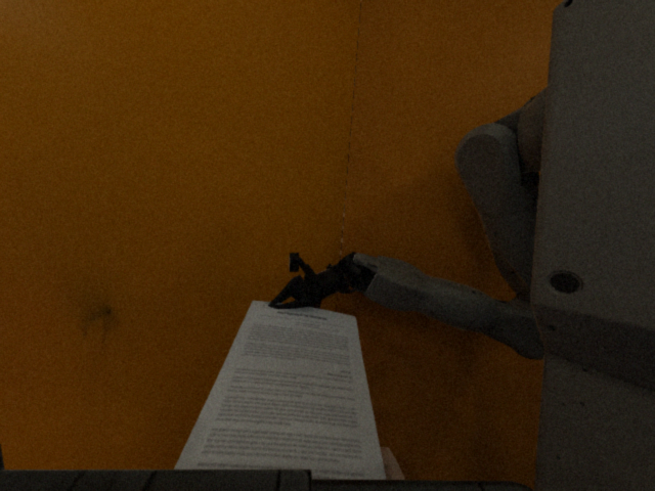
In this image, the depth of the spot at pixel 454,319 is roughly 45 centimetres.
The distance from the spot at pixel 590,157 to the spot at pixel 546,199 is 6 centimetres.
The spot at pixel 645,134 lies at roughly 21 centimetres from the camera.
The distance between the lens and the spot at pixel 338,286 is 44 centimetres.
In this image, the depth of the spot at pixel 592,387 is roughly 26 centimetres.
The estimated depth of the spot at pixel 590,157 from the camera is 24 centimetres.
